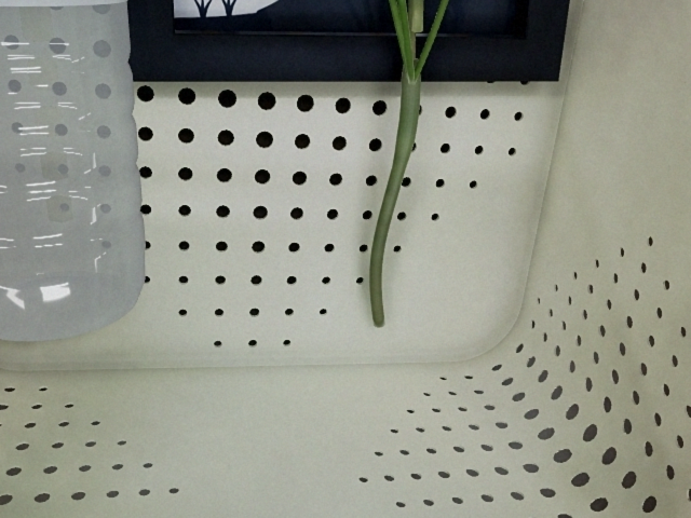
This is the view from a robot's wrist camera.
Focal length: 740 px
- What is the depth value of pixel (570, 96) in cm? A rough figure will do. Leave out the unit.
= 29
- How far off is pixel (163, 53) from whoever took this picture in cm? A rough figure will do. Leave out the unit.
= 24
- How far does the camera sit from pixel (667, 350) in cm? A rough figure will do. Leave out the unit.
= 23
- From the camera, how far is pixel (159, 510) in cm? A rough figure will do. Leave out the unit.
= 23
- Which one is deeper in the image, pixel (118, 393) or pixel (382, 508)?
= pixel (118, 393)
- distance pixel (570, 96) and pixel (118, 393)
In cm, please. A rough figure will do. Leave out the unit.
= 21
